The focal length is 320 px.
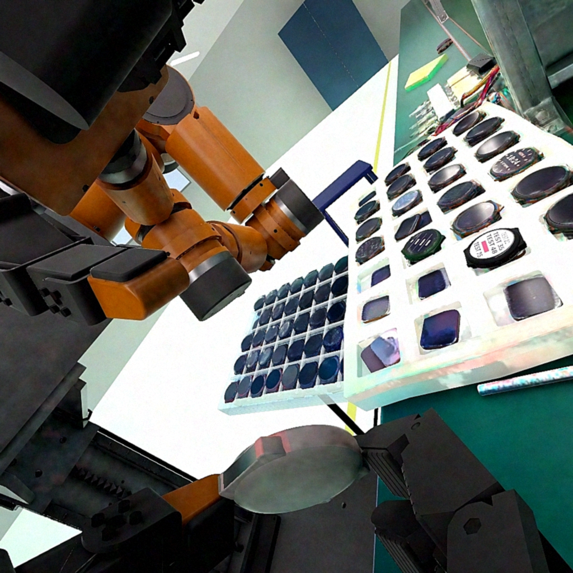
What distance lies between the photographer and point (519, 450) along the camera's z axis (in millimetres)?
254

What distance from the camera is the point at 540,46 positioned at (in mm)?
509

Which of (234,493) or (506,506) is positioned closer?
(506,506)

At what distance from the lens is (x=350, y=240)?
0.632m

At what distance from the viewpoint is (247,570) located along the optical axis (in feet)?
2.426

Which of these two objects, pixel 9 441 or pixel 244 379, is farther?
pixel 244 379

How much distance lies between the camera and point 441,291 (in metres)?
0.366

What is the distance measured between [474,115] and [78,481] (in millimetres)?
997

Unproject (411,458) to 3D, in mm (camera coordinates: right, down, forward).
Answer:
(39, 53, 100)

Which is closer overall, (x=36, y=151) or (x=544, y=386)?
(x=36, y=151)

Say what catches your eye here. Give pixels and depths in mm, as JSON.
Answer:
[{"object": "cream block", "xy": [454, 85], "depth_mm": 902}, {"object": "marker", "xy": [496, 385], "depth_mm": 290}, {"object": "black watch", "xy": [495, 144], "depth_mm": 479}]

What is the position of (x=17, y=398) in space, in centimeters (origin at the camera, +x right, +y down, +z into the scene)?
(-30.9, 12.9, 37.0)

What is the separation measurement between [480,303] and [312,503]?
268 millimetres

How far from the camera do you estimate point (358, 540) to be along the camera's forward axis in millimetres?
634

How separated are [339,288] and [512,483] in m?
0.539

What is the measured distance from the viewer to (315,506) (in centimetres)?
74.7

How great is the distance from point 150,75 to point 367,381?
32.9cm

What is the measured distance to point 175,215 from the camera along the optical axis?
0.349 metres
